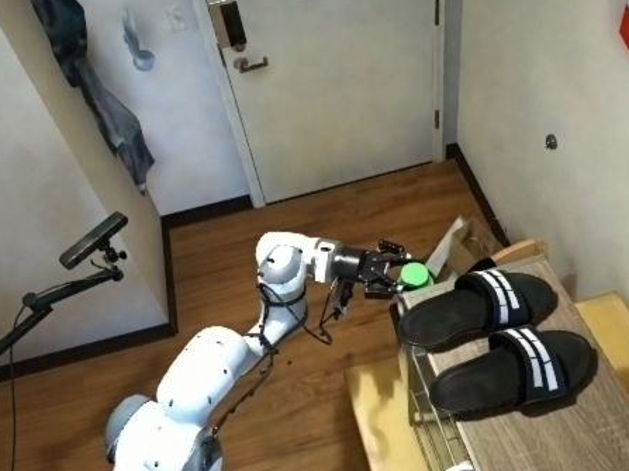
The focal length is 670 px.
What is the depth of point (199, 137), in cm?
295.3
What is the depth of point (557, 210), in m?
2.308
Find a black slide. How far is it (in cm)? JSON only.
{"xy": [424, 325], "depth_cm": 125.2}
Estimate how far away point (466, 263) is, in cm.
255.4
